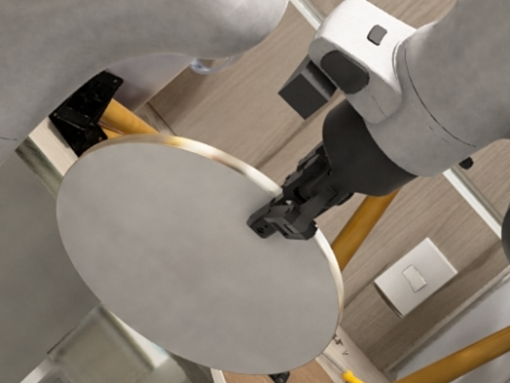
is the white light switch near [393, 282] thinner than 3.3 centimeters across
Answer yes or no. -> No
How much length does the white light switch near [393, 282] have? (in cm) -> I make the white light switch near [393, 282] about 12.0 centimeters.
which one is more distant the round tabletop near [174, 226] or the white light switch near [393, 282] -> The white light switch is more distant.
